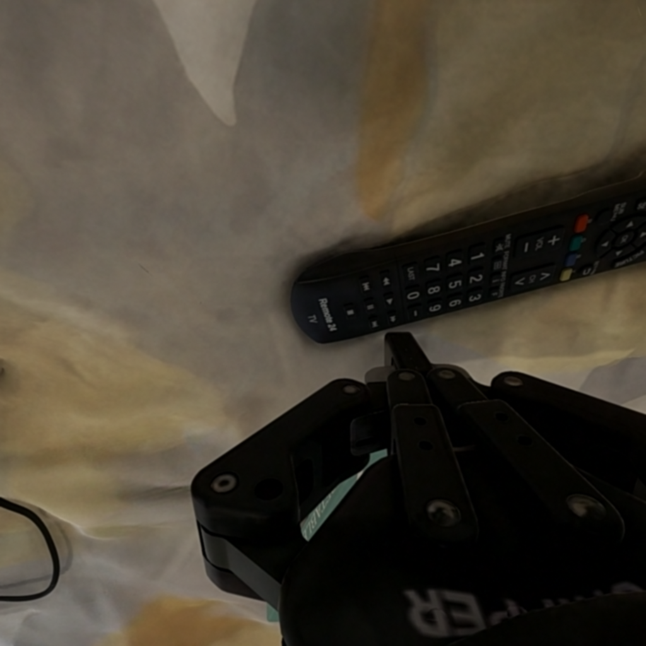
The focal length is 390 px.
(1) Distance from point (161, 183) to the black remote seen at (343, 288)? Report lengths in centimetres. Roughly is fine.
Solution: 9 cm
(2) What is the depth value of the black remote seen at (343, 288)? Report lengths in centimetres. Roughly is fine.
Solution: 19 cm
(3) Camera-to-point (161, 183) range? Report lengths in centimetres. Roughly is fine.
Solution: 17 cm
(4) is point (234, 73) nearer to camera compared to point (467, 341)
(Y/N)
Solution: Y
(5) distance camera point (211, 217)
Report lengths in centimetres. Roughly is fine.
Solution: 17 cm
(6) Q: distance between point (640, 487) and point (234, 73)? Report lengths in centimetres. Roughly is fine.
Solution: 19 cm
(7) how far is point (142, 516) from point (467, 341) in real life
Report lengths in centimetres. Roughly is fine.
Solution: 26 cm
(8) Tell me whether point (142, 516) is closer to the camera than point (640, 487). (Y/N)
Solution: N
